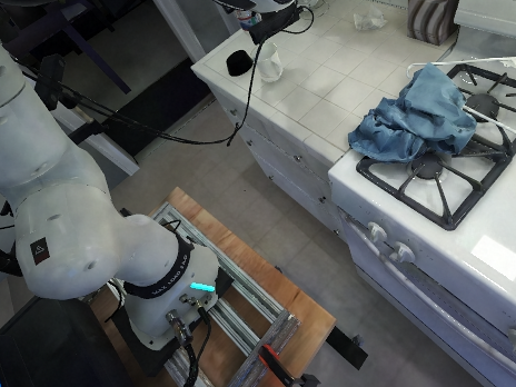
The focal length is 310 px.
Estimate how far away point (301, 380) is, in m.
0.612
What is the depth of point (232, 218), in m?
1.891
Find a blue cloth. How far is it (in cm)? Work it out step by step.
Location: (405, 140)
Opposite edges: (377, 159), (462, 92)
Apparent span = sqrt((462 - 377)**2 + (159 - 92)**2) = 108 px
True span ~ 24.0 cm
Distance from the camera = focal length * true span / apparent span = 310 * 24.0 / 108 = 68.9 cm
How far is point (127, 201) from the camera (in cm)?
220.5
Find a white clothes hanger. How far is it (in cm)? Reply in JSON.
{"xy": [510, 63], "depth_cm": 70.4}
